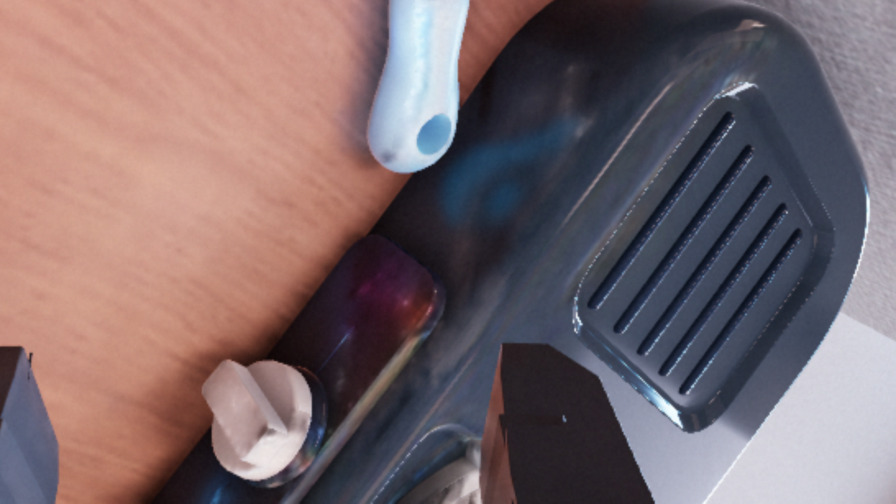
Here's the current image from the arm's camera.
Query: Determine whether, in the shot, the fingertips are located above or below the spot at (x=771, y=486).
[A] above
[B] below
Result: A
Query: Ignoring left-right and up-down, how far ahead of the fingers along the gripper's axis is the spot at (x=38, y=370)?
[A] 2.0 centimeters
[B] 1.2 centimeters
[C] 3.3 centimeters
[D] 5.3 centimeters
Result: D
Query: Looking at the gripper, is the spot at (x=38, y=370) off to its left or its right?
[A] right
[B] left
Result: B
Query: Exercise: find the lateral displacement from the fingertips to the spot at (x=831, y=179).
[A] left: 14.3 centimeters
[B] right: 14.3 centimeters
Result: B
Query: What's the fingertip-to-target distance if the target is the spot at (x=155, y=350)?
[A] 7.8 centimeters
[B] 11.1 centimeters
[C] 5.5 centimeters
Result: B
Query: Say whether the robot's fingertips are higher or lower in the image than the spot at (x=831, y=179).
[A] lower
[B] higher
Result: A
